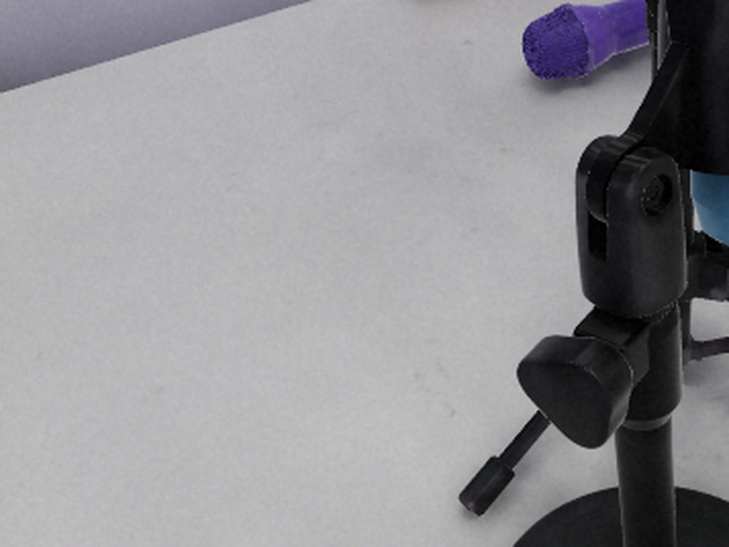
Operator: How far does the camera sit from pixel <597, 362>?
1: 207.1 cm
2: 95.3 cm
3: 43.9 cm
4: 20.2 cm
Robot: 4
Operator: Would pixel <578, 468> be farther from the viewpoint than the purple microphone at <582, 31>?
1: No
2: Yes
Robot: 1
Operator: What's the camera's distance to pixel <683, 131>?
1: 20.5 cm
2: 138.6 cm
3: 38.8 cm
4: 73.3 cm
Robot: 1
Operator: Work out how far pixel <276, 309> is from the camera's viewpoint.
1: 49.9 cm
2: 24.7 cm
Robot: 1
